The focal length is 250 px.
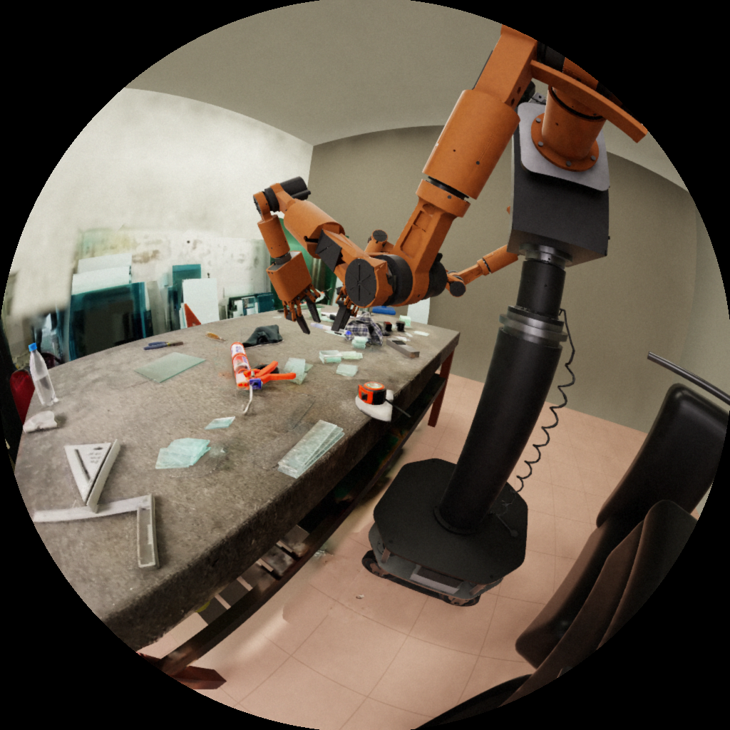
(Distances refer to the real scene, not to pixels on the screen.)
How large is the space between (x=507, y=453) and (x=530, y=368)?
20.9cm

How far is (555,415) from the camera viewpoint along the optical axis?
0.488 meters

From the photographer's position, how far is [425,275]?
0.953ft

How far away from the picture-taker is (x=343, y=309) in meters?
0.649

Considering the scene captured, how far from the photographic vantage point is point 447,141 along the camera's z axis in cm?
16.8

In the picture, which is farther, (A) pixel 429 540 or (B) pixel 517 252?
(A) pixel 429 540

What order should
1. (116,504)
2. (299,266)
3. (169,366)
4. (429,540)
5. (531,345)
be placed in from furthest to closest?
(169,366)
(429,540)
(299,266)
(531,345)
(116,504)

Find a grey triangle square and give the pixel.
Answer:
[95,455]

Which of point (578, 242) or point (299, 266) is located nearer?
point (578, 242)

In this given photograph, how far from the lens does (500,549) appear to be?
0.535m

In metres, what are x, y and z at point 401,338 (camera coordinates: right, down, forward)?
(0.186, -0.135, 1.270)

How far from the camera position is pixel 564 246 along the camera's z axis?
30.8 cm

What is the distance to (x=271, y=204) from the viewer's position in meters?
0.387

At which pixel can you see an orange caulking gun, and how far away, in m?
[242, 375], 0.622 m

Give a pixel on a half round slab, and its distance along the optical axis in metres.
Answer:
(375, 410), 0.594 metres

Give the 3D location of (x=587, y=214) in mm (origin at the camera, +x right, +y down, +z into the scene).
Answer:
(362, -246, 246)

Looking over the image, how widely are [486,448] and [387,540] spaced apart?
375 millimetres

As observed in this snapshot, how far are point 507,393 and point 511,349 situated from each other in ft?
0.297

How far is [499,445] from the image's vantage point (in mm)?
496

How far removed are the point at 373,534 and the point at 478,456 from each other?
47.9cm
